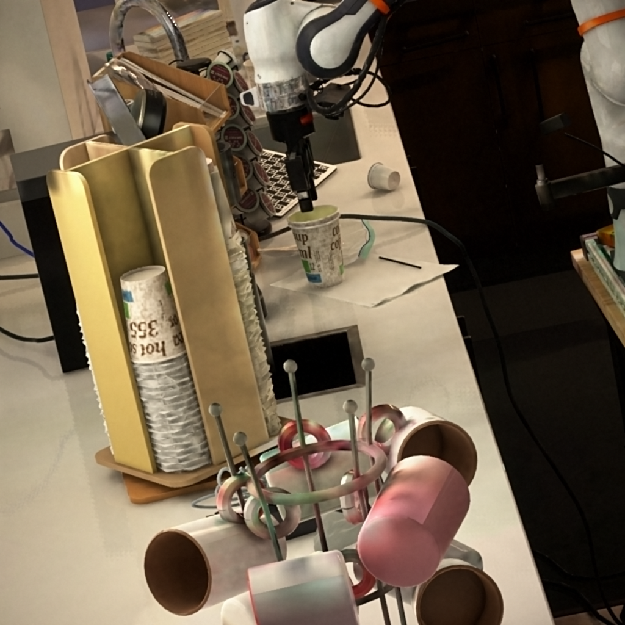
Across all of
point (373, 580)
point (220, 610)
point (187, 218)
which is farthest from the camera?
point (187, 218)

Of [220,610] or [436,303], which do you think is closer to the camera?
[220,610]

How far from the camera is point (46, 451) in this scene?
3.58 m

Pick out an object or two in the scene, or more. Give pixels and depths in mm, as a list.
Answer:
- mug tree [301,450]: 2495 mm
- paper cup [311,218]: 4089 mm

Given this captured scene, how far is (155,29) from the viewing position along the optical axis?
5.63 meters

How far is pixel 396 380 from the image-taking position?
3.57 metres

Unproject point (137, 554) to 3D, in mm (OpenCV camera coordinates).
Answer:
(-227, 312, 3144)

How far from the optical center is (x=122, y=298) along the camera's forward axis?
3.29 metres

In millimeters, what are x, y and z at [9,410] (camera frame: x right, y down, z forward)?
(-471, 152, 3786)

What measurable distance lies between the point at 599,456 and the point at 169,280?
7.527ft

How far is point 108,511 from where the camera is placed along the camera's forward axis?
3.30 metres

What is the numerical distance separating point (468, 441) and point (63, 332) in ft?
4.82

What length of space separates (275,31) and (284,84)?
88 millimetres

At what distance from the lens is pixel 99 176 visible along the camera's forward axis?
127.67 inches

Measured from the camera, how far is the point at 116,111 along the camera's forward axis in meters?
3.80

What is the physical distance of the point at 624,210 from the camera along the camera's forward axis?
4.00m

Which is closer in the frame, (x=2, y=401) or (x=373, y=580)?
(x=373, y=580)

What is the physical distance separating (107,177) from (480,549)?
2.398ft
